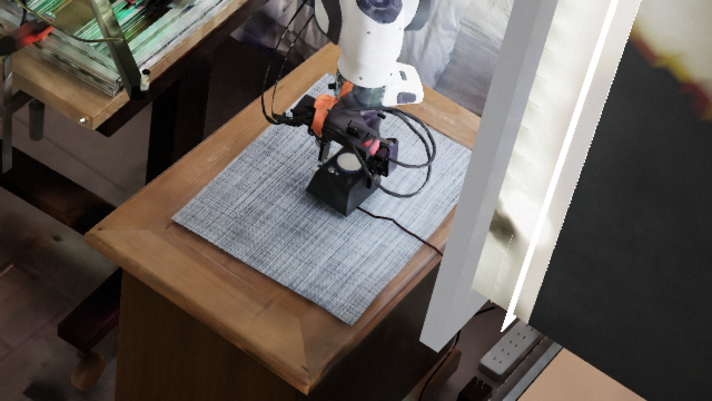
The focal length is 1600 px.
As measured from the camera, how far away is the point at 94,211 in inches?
122.15

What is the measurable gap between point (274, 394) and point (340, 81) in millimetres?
485

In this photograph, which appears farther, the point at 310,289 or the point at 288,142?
the point at 288,142

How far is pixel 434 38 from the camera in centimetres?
297.4

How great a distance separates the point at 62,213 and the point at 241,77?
71.0 centimetres

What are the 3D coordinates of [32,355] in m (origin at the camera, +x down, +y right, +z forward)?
(0.293, -0.610, 3.022)

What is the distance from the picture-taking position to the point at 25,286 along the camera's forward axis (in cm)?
313.4

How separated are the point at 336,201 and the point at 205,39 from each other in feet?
1.296

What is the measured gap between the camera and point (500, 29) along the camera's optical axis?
9.482ft

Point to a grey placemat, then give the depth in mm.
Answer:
[269,189], 2522 mm

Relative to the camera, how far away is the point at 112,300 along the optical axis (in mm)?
2947

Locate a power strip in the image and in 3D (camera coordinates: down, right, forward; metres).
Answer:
[514,345], at (0.288, 0.315, 3.178)

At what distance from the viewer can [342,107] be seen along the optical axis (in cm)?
235.5

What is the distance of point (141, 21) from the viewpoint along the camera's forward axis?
2.583m

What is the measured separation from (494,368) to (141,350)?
828 millimetres

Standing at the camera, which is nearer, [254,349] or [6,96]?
[254,349]

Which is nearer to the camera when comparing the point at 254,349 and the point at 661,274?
the point at 661,274

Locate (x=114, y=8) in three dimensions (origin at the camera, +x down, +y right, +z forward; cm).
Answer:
(-31.4, -39.5, 261.6)

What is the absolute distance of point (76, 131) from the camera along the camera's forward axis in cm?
345.1
